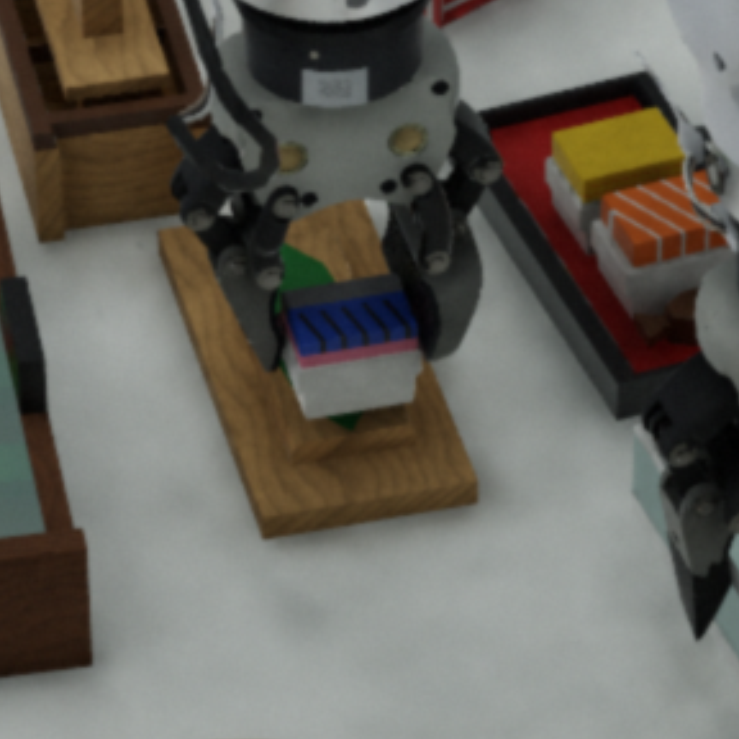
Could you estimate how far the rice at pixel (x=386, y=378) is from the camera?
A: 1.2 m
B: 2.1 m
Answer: B
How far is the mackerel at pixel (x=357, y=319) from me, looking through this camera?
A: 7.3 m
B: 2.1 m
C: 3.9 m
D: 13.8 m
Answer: B
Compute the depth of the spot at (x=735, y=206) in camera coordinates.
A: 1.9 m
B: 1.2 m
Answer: A
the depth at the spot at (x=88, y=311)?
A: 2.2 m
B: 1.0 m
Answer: A
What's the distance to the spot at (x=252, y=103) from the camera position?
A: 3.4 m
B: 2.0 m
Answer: B
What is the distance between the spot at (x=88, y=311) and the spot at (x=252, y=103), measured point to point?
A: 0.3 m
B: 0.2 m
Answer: B
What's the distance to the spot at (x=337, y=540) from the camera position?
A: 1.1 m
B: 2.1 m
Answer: B
